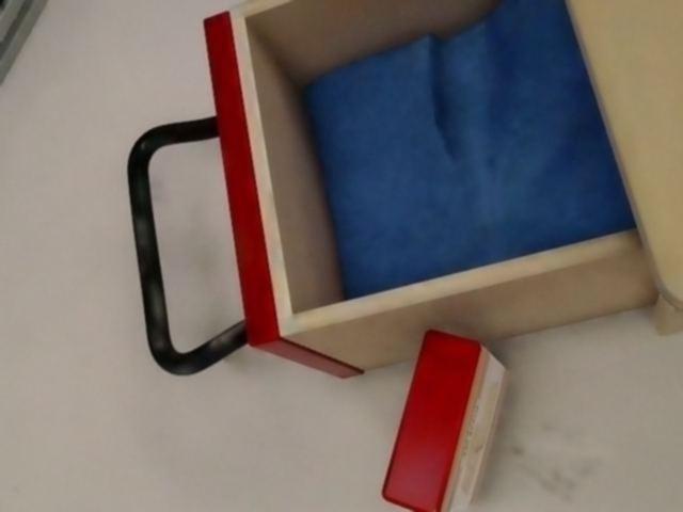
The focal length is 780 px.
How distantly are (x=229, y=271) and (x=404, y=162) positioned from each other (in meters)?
0.10

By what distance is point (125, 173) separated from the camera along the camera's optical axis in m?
0.36

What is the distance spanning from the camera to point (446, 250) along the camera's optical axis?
0.27 metres

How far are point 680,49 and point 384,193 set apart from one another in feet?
0.39

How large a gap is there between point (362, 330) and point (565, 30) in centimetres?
11.3

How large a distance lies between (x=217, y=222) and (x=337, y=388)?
0.09 metres

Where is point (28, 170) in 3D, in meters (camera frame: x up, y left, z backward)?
(0.042, 0.154, -0.382)

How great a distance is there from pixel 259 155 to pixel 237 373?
0.378 feet

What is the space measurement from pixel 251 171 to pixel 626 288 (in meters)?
0.12

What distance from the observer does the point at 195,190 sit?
13.72 inches

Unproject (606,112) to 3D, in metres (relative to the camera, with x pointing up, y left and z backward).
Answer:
(0.036, -0.066, -0.193)

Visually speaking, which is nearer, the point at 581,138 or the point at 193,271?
the point at 581,138

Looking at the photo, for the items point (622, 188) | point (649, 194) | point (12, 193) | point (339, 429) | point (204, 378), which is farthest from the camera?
point (12, 193)

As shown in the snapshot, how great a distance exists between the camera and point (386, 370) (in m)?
0.30

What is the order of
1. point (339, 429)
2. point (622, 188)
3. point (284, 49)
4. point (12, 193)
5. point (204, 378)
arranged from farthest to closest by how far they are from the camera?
point (12, 193)
point (204, 378)
point (339, 429)
point (284, 49)
point (622, 188)

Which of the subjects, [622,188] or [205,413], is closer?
[622,188]

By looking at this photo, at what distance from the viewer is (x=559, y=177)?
0.24 meters

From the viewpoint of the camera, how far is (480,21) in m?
0.27

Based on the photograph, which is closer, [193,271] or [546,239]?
[546,239]

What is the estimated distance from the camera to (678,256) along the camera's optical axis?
17.9 centimetres

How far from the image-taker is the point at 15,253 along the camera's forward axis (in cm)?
37.1

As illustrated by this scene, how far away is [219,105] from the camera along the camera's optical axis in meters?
0.25

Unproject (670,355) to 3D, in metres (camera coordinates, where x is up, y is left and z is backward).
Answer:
(-0.035, -0.115, -0.271)
